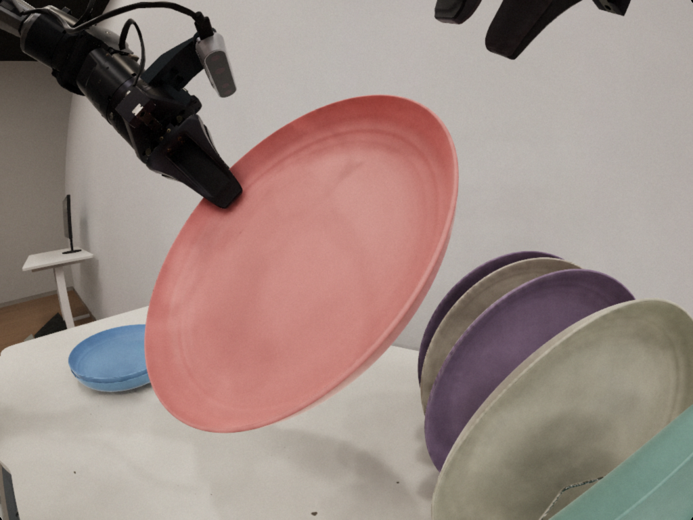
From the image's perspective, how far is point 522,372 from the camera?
0.101 m

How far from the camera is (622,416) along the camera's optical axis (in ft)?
0.368

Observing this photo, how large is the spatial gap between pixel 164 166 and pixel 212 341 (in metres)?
0.133

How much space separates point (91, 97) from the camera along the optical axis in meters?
0.164

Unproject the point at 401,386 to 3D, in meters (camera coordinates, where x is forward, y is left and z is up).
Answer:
(0.374, -0.075, -0.172)

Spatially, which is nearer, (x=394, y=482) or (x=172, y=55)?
(x=172, y=55)

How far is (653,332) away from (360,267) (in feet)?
0.590

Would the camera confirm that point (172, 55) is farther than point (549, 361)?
Yes

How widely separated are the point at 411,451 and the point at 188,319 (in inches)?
9.59

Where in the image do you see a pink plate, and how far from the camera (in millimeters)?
(256,277), 159 millimeters

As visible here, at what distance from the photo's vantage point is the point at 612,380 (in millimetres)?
114

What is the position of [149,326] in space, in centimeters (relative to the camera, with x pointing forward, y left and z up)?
(15.3, 12.2, -4.1)

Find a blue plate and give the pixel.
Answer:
(93,363)

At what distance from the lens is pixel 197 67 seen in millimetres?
210

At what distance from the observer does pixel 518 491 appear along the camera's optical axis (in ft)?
0.416

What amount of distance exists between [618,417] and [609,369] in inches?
1.74

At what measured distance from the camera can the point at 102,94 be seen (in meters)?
0.161

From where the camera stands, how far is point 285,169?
0.692ft

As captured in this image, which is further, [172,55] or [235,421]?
[172,55]
